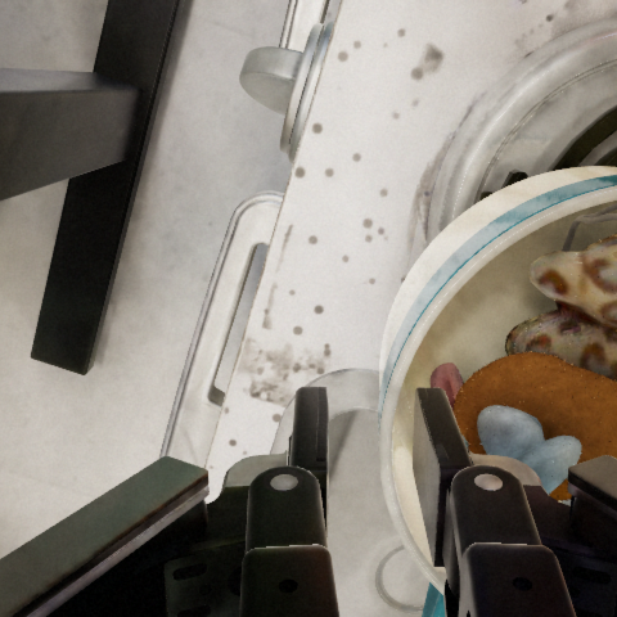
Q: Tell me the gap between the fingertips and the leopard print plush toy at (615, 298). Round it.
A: 7 cm
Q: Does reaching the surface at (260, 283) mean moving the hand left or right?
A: left
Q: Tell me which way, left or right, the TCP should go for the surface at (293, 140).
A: left
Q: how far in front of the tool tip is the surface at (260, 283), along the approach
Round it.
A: 8 cm
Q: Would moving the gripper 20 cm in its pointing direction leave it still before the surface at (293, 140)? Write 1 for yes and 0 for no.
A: 0
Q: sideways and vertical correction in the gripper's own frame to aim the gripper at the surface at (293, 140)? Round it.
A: left 2 cm; up 5 cm
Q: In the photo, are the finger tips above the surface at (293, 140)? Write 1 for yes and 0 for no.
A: 0
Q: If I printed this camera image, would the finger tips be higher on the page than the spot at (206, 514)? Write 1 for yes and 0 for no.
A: 1
